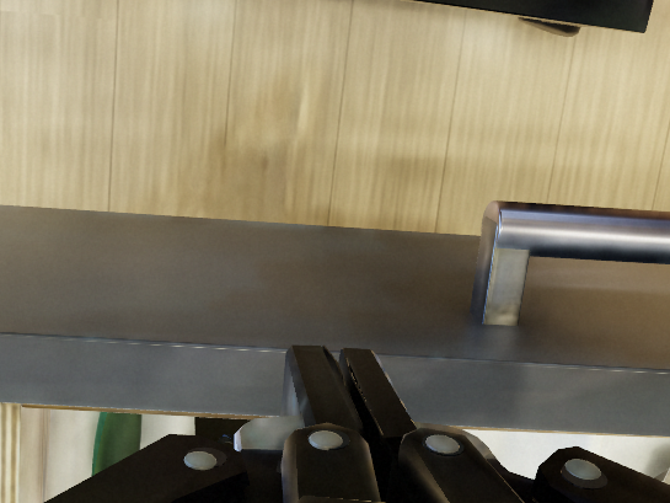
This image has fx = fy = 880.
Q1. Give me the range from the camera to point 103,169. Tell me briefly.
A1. It's roughly 41.4 inches from the lens.

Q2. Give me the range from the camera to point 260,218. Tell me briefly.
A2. It's roughly 43.3 inches from the lens.

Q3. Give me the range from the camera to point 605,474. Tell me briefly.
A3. It's roughly 5.0 inches from the lens.

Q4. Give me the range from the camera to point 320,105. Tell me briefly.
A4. It's roughly 42.4 inches from the lens.

